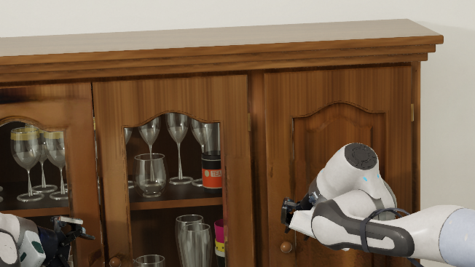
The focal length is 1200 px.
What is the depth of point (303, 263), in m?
2.765
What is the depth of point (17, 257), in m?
2.297
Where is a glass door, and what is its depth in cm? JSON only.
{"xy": [183, 174], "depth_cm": 267.4}
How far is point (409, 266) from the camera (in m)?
2.790
